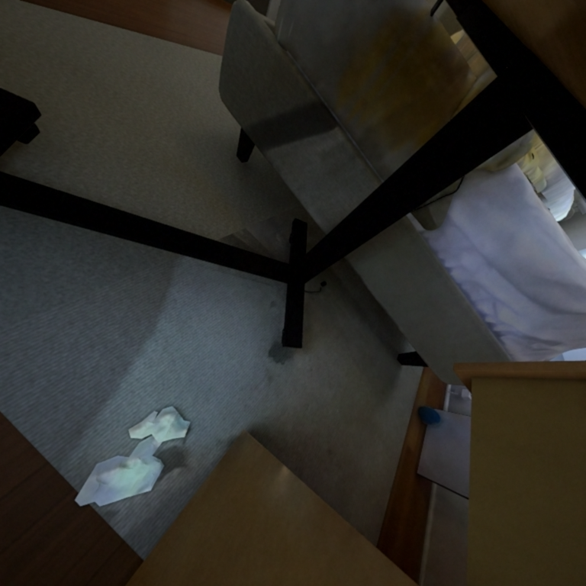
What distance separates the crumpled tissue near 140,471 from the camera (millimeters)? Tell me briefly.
Depth: 454 millimeters.
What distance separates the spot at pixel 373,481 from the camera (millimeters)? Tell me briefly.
Depth: 752 millimeters.
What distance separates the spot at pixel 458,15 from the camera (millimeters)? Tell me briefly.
Depth: 355 millimeters.
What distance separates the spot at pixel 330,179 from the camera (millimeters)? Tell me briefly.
Depth: 672 millimeters.
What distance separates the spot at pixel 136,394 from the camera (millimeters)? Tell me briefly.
Depth: 505 millimeters.
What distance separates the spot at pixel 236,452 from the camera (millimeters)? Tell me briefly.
Depth: 496 millimeters.
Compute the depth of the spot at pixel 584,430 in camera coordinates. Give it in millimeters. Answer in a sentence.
Its depth is about 188 millimeters.
